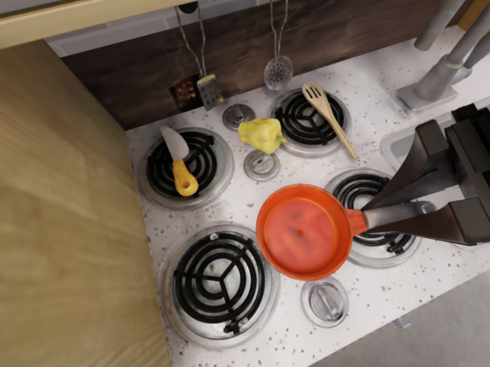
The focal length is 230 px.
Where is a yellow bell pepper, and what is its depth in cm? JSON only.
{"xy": [264, 133], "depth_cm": 30.6}
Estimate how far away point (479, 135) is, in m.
0.12
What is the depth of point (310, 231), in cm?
24.2
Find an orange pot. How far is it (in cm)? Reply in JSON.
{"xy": [323, 237], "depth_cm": 23.9}
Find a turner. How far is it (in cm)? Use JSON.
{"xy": [208, 78], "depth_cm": 29.2}
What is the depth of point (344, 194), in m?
0.30
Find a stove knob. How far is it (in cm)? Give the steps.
Pixel: (326, 305)
Opposite edges: (308, 302), (343, 302)
Span in pixels = 343 - 308 = 35 px
Physical span: about 3.7 cm
Distance from the camera = focal length * physical span / span in pixels = 230 * 3.7 / 35 = 24.3 cm
